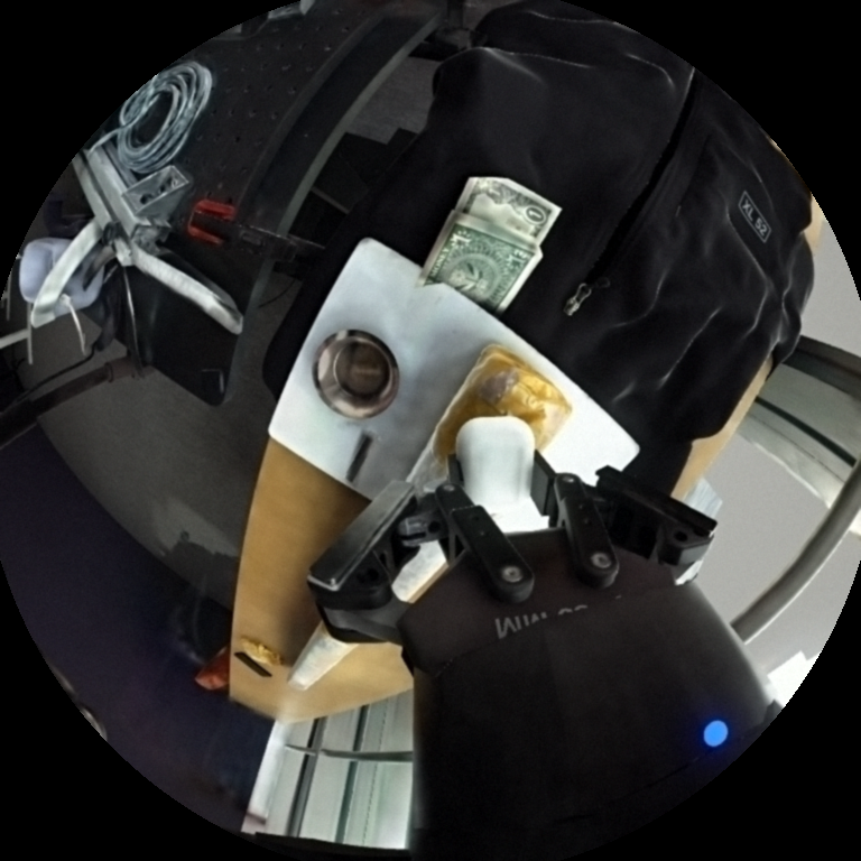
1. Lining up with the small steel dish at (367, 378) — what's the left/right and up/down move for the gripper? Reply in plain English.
Move 8.4cm left and 3.8cm up.
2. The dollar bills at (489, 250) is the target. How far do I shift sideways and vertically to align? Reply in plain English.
0.6cm right and 13.2cm up should do it.
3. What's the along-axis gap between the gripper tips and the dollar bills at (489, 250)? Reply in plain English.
I'd say 5.8cm.
